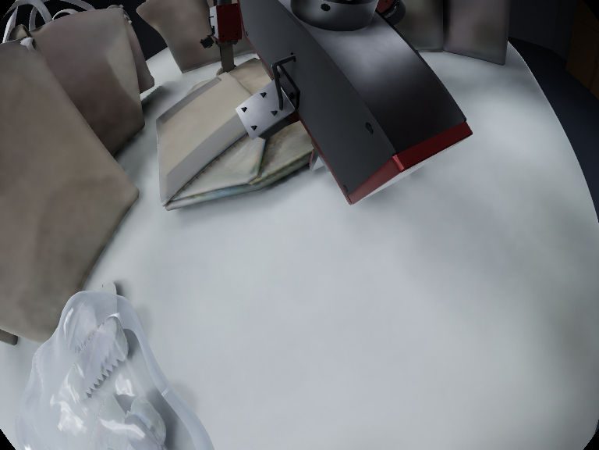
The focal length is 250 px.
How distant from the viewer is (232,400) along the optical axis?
0.481ft

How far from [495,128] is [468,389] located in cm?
30.1

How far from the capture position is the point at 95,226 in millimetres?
247

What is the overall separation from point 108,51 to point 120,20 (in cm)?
7.1

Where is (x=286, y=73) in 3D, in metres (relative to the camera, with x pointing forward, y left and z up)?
(0.122, 0.007, 0.085)

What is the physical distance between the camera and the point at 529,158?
0.20m

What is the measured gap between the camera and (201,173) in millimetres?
242

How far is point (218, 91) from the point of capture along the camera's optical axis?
1.118 ft

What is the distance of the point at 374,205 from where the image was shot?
215 millimetres

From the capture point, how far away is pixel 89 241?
0.24m

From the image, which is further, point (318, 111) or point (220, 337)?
point (220, 337)

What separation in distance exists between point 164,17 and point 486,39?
33.68 inches

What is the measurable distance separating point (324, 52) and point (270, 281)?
0.541 ft

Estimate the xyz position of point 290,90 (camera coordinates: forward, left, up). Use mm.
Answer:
(129, 5, 77)

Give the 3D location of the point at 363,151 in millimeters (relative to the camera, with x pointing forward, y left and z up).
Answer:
(94, -26, 29)

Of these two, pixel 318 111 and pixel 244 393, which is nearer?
pixel 318 111

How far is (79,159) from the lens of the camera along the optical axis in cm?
21.0

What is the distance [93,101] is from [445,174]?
0.60 meters

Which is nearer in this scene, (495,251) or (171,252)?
(495,251)

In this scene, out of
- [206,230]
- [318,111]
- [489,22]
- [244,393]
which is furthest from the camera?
[489,22]

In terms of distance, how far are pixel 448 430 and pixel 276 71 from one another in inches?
9.29

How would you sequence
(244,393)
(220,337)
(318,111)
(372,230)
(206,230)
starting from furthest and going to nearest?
1. (206,230)
2. (372,230)
3. (220,337)
4. (244,393)
5. (318,111)

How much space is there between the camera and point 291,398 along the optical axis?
0.465ft
